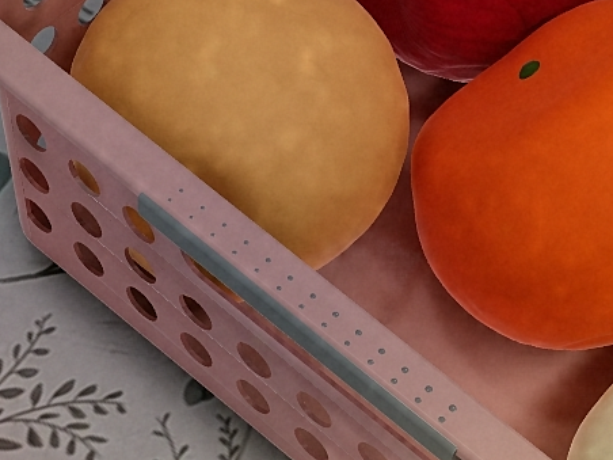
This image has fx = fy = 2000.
Tell me the distance from the viewpoint to pixel (574, 177).
A: 140 mm
B: 238 mm
C: 404 mm
Answer:
C
How far away does the orange fruit at (593, 117) sit from the point where this was shot?
A: 281 mm
B: 196 mm
C: 404 mm
Answer:
C
What's the depth to pixel (330, 200)?
A: 270 mm
B: 418 mm
Answer:
B
